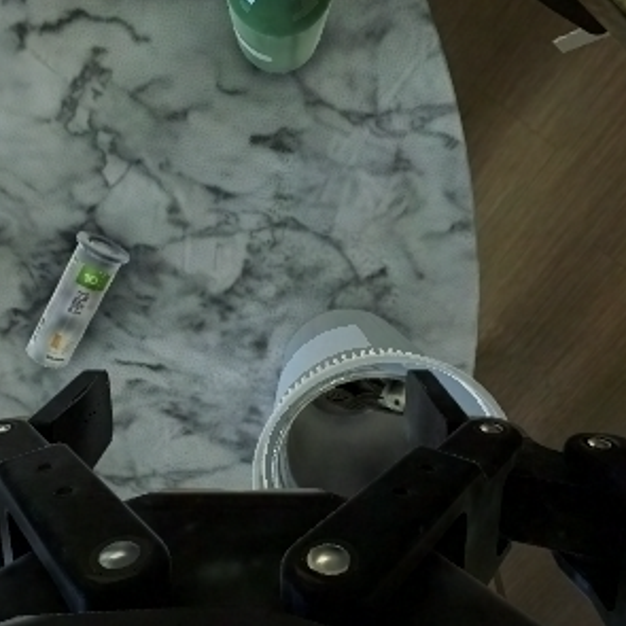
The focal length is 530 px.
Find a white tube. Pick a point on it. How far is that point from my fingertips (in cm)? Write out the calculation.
Where the fingertips would meet: pixel (258, 385), depth ≈ 16.6 cm
White tube: pixel (45, 342), depth ≈ 33.0 cm
Forward = object depth - fingertip depth = 33.0 - 16.6 = 16.4 cm
Right of the fingertips ≈ -14.0 cm
Down from the fingertips ≈ -0.4 cm
Distance = sqrt(forward^2 + right^2 + down^2) = sqrt(16.4^2 + (-14.0)^2 + (-0.4)^2) = 21.6 cm
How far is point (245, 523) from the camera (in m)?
0.081
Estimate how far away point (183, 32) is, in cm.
31.1
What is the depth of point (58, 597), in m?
0.066
